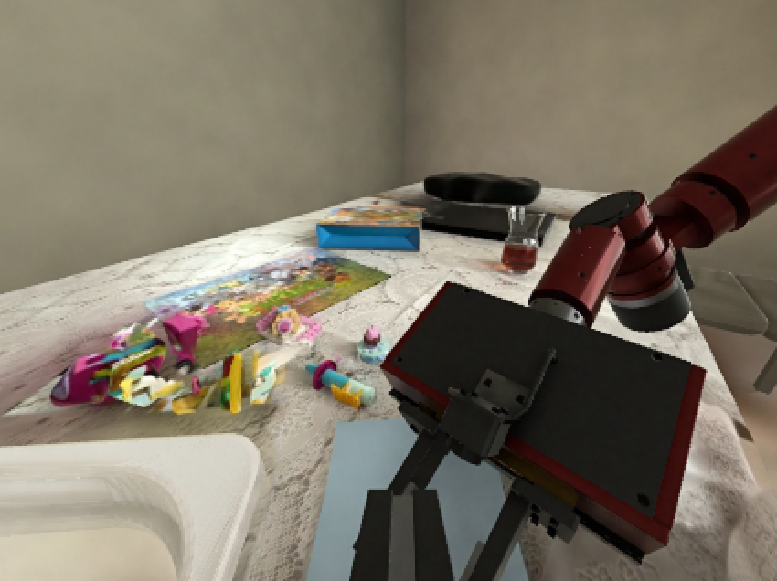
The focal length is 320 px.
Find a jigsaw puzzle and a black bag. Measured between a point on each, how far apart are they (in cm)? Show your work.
Jigsaw puzzle: pixel (240, 293), depth ≈ 48.6 cm
Black bag: pixel (485, 181), depth ≈ 105.5 cm
Difference across the image ≈ 62.8 cm
Depth difference = 105.5 − 48.6 = 56.9 cm
Straight-line distance = √(difference across the image² + depth difference²) = √(62.8² + 56.9²) = 84.7 cm
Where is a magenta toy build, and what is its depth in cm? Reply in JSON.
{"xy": [139, 348], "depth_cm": 31.0}
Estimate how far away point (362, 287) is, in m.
0.504
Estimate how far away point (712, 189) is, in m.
0.252
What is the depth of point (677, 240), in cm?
26.0
